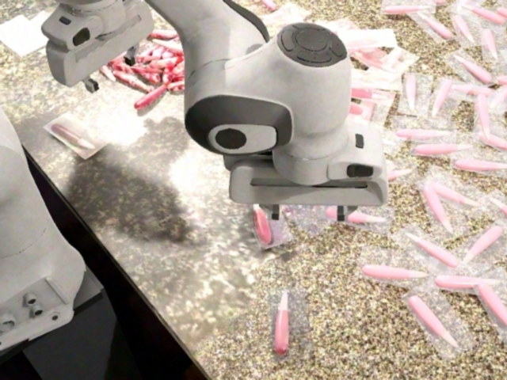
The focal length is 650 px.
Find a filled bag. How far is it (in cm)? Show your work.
Pixel: (293, 302)
Endpoints: (269, 325), (307, 321)
Size in the image = √((307 − 269)² + (325 − 321)²) = 38 px
Real size ≈ 5.6 cm
Depth = focal length × real size / size in the image = 650 × 5.6 / 38 = 95.8 cm
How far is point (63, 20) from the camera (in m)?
1.009
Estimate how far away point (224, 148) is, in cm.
68.3
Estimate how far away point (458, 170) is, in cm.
114.6
